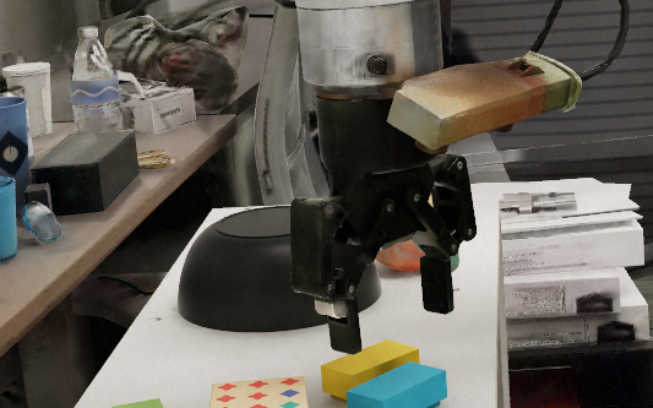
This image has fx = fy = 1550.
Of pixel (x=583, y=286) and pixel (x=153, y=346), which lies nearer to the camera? pixel (x=153, y=346)
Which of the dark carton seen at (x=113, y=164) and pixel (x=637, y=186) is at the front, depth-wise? dark carton seen at (x=113, y=164)
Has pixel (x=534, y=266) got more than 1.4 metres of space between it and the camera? Yes
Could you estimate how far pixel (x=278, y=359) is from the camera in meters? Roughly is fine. 1.1
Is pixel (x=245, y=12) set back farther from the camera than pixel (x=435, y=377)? Yes
